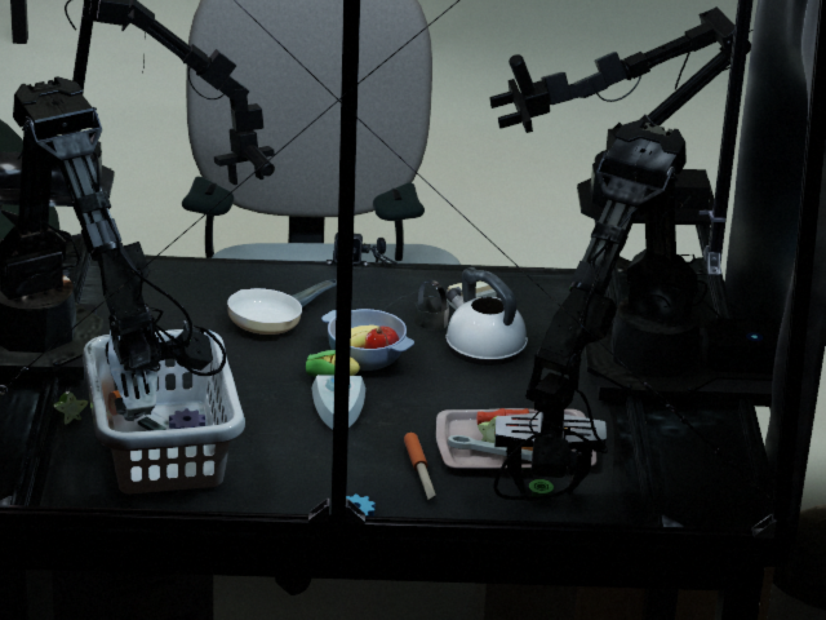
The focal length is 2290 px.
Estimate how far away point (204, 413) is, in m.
3.333
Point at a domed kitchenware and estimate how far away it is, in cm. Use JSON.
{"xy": [498, 335], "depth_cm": 346.0}
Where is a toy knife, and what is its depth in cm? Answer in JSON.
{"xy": [421, 463], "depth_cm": 321.5}
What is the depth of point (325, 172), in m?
4.326
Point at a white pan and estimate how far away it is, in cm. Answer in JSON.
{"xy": [270, 320], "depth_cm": 356.9}
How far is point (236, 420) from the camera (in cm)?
311.7
